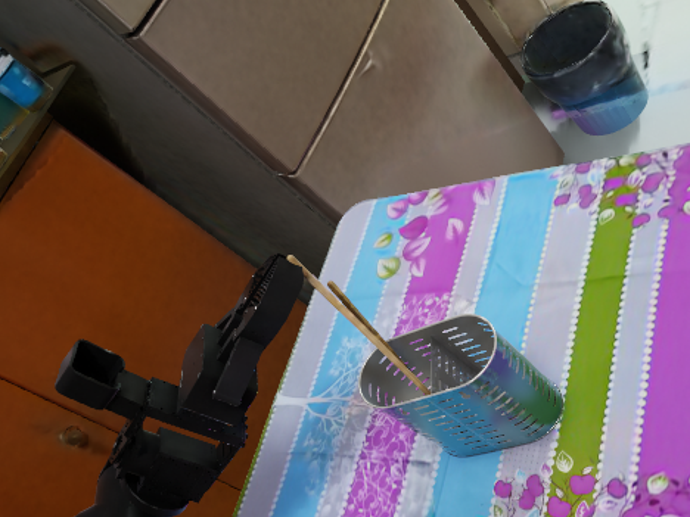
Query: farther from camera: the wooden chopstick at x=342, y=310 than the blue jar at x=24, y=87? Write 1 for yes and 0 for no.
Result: 0
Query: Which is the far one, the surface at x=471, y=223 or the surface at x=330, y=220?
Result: The surface at x=330, y=220
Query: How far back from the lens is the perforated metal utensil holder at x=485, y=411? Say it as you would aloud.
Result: Six hundred sixty millimetres
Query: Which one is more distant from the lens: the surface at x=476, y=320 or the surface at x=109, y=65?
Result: The surface at x=109, y=65
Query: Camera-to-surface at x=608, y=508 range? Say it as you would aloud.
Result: Six hundred twenty-nine millimetres
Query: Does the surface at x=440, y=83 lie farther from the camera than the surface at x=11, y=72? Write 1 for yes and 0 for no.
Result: 1
